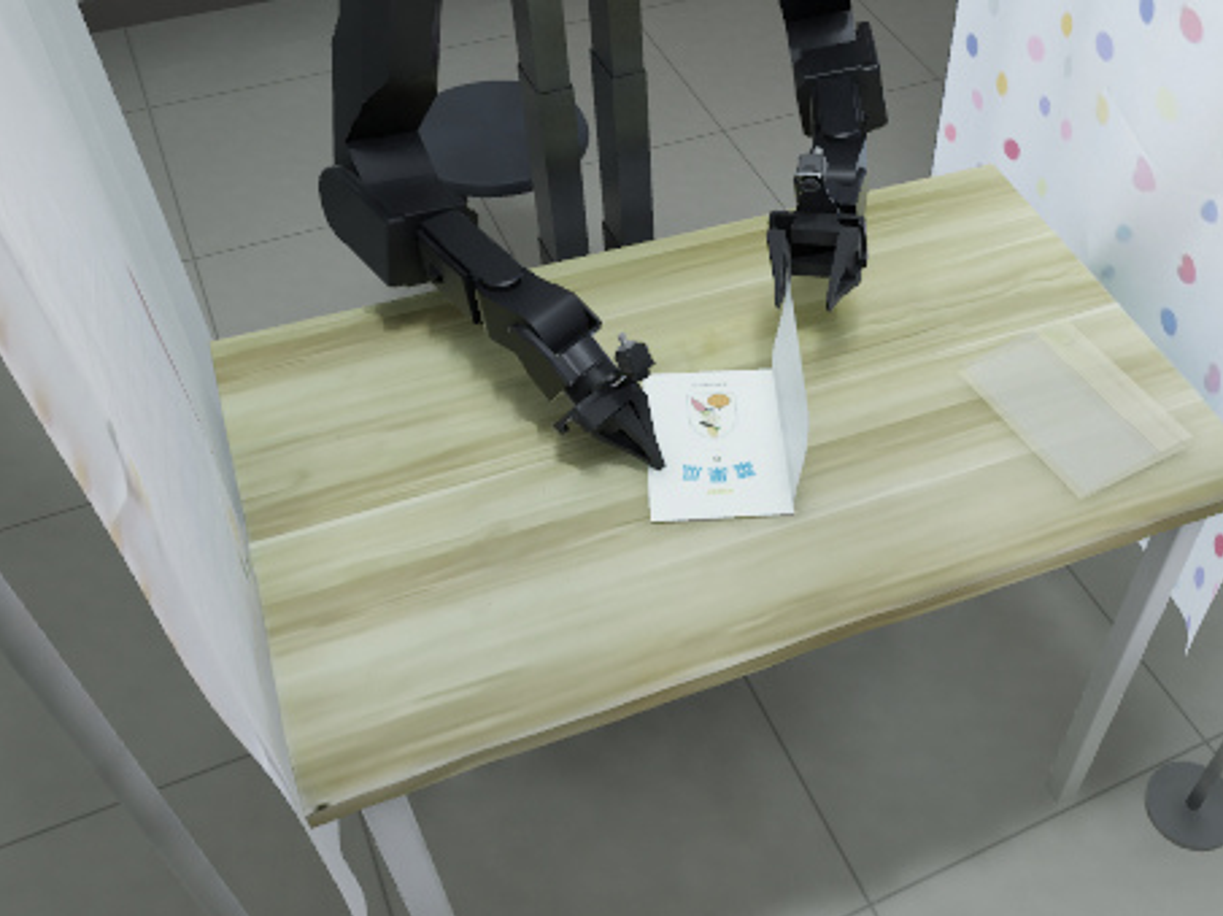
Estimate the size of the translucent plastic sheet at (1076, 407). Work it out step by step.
Physical size: about 21.0 cm
Endpoints: (1009, 340), (1139, 470)
Size in the image = sqrt((1139 - 1009)^2 + (470 - 340)^2) = 184 px
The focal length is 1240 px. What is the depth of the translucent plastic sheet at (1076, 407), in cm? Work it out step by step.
Distance = focal length * physical size / size in the image = 1240 * 21.0 / 184 = 141.5 cm
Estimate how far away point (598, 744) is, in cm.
188.4
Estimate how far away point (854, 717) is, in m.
1.936
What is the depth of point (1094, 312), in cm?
146.0
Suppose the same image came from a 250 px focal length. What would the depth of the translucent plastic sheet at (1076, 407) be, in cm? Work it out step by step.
Distance = focal length * physical size / size in the image = 250 * 21.0 / 184 = 28.5 cm
